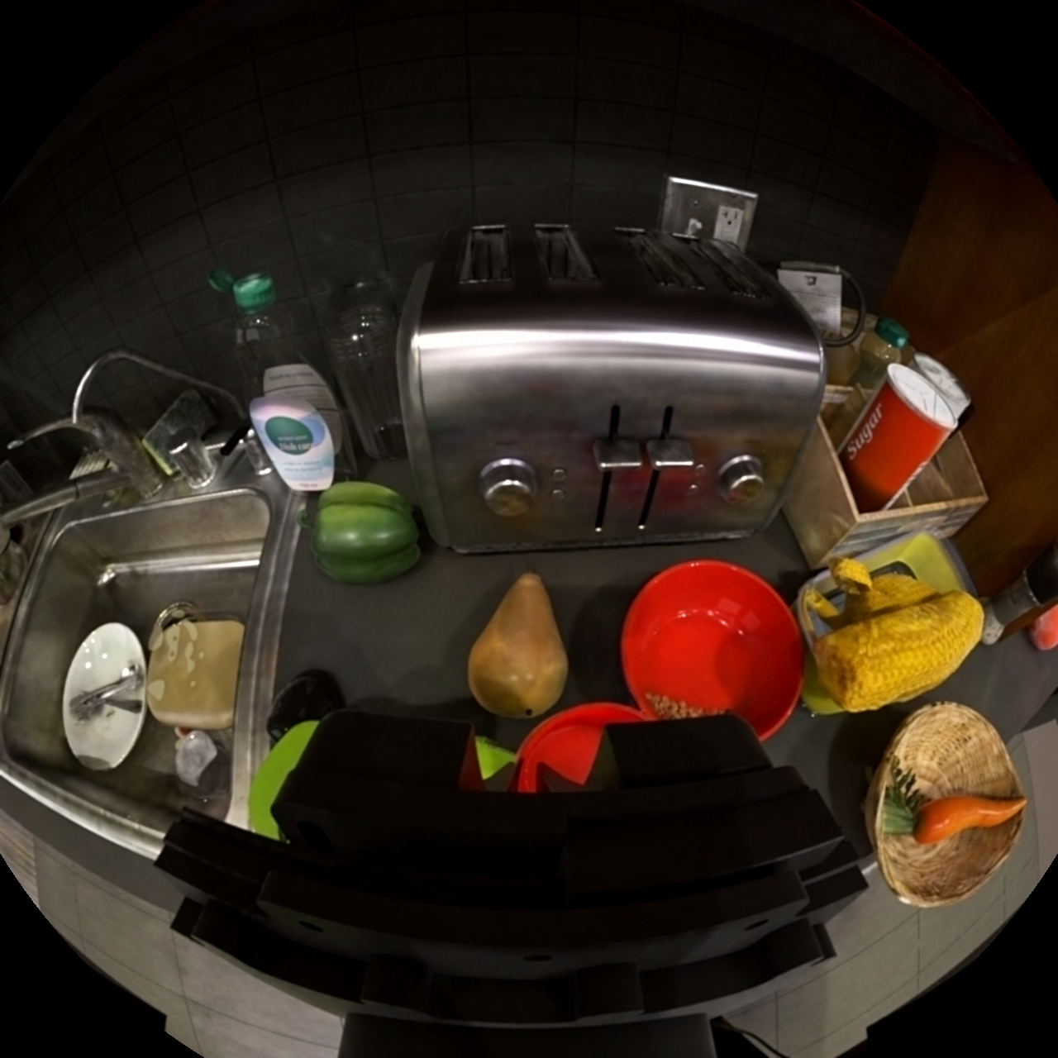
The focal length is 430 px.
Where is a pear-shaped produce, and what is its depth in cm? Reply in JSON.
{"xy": [526, 684], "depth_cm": 24.5}
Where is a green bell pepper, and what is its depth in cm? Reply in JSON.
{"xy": [367, 521], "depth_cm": 29.4}
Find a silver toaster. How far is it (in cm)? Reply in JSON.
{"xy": [620, 335], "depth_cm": 22.1}
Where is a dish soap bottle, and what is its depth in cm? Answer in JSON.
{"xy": [296, 447], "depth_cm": 33.3}
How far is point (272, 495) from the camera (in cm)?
40.5
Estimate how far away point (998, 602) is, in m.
0.27
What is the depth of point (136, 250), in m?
0.27
